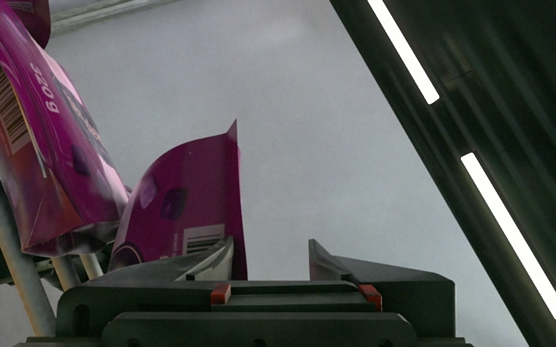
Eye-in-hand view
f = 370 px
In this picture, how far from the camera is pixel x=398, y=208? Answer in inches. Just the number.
30.8
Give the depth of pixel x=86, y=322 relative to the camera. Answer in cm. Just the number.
7.5
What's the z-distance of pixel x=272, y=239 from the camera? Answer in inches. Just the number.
28.4
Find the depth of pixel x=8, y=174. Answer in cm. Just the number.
17.7
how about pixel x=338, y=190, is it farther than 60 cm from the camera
yes
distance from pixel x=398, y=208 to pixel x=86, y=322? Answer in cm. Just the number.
76.4
